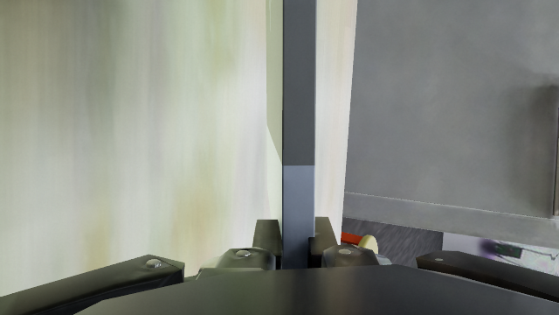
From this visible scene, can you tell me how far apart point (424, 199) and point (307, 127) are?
1.26m

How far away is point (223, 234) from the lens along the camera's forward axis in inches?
16.04

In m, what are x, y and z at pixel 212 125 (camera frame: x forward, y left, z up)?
(0.378, 0.044, 0.021)

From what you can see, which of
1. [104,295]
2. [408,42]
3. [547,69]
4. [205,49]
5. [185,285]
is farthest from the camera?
[408,42]

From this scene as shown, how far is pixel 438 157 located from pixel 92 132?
1167 mm

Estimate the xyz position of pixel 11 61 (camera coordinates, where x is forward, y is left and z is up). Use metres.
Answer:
(0.228, 0.106, 0.038)

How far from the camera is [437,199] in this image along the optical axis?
4.401 ft

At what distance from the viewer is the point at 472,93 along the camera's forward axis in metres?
1.32

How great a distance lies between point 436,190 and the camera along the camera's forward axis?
52.88 inches

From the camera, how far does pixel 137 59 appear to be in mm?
300

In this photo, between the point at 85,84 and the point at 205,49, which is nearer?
the point at 85,84

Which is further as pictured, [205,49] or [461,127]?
[461,127]

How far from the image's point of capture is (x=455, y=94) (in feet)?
4.39

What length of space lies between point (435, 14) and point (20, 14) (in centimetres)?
126.4

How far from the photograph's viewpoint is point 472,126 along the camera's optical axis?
132.0cm

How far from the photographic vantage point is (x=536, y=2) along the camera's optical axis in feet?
4.20

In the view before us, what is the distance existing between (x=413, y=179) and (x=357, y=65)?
31.7cm

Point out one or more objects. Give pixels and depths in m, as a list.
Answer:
- thin book (285, 108): 0.138 m
